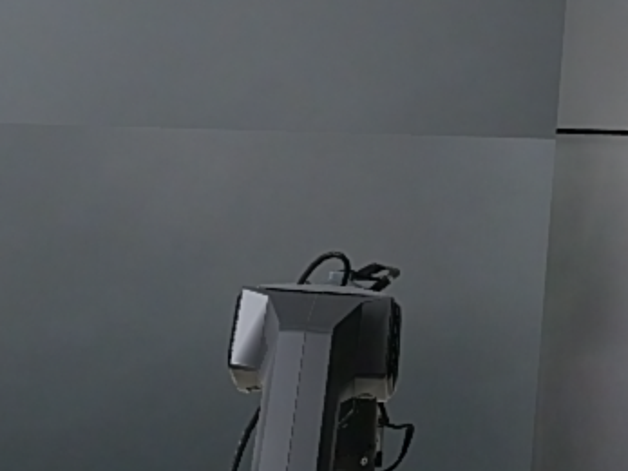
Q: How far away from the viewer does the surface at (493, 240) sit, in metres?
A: That's 2.3 m.
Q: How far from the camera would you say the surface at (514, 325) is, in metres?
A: Estimated at 2.3 m.
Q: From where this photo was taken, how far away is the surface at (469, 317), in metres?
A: The depth is 2.3 m.
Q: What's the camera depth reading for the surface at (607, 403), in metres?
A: The camera is 2.6 m from the surface at (607, 403).
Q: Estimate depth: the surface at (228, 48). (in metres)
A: Looks like 2.1 m.
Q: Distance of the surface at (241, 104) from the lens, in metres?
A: The camera is 2.1 m from the surface at (241, 104).
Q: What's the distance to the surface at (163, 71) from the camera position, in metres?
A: The surface at (163, 71) sits about 2.0 m away.
